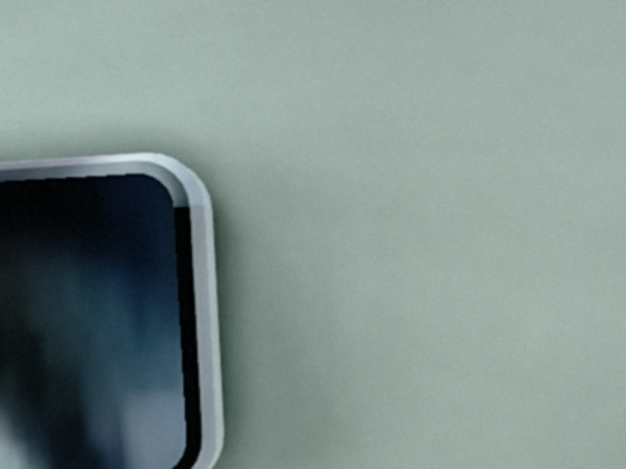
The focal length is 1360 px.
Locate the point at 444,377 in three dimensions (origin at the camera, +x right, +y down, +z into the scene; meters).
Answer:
(0.019, 0.021, 0.201)

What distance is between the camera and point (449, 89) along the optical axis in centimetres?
20.4

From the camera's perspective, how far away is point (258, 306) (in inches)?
8.01

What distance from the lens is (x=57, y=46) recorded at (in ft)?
0.680

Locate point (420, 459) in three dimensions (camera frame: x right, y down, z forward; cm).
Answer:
(1.6, 3.3, 20.1)

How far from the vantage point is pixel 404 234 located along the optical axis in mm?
203

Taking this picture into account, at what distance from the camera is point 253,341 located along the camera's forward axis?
203 millimetres

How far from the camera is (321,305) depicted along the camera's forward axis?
20.3 cm

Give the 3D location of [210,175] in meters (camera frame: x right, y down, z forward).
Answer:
(-0.015, -0.009, 0.205)

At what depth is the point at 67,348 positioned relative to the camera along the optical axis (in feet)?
0.614

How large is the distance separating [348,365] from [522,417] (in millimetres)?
27

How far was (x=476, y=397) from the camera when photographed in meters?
0.201

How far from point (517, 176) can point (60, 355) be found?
0.235 ft

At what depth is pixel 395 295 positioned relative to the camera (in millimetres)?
202
